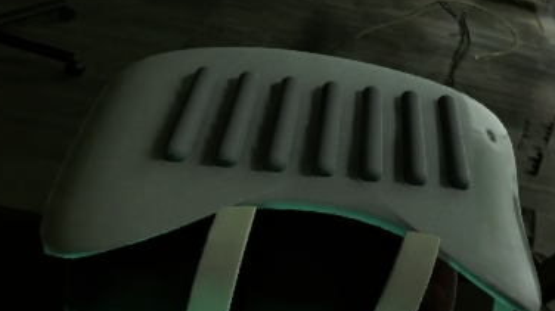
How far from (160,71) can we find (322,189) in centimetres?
9.4

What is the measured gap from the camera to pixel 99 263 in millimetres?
185

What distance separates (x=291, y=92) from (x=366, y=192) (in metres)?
0.055

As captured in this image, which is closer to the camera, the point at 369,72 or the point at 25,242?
the point at 369,72

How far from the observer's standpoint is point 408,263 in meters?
0.136

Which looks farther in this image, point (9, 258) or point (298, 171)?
point (9, 258)

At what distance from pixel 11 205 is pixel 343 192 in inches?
53.10

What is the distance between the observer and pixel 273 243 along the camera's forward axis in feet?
0.603

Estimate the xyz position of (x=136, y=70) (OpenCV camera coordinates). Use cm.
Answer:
(-5.9, -4.0, 20.2)

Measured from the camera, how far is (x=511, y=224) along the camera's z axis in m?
0.146

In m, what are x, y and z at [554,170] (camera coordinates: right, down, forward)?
(1.032, 0.062, 1.351)

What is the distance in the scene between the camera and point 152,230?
0.475 feet

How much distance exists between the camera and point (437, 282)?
0.191 metres

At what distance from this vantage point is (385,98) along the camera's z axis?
0.597 feet

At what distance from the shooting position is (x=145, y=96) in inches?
7.24

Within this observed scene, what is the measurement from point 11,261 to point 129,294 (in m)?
0.207

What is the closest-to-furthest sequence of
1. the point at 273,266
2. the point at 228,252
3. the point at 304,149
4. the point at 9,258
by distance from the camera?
the point at 228,252 < the point at 304,149 < the point at 273,266 < the point at 9,258

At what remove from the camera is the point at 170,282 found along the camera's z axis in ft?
0.601

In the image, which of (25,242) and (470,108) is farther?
(25,242)

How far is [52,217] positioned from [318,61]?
120 millimetres

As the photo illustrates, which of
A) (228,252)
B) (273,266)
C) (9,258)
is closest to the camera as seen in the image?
(228,252)

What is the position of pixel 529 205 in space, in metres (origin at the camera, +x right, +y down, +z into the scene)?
(0.853, 0.175, 1.257)

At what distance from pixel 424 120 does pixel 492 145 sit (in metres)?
0.033
